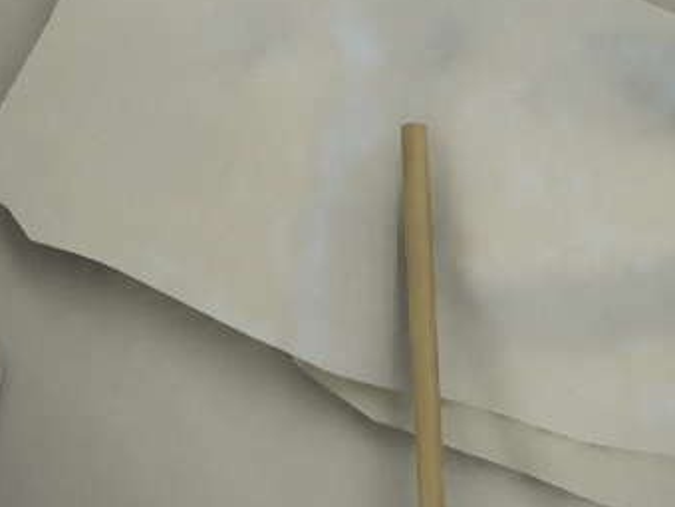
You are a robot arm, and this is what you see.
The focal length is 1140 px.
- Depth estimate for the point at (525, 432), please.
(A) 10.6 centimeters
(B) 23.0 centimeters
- (B)
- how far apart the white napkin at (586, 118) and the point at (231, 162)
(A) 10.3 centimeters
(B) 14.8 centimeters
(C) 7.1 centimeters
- (C)
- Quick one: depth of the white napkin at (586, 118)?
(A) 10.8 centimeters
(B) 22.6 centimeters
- (B)
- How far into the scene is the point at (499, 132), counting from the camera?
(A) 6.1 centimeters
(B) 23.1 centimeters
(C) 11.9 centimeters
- (B)
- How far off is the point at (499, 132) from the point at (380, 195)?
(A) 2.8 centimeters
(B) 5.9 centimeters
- (A)
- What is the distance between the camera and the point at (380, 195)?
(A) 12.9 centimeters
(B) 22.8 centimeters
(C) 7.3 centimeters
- (B)
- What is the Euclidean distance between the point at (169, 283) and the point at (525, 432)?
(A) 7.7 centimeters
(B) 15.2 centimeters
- (A)
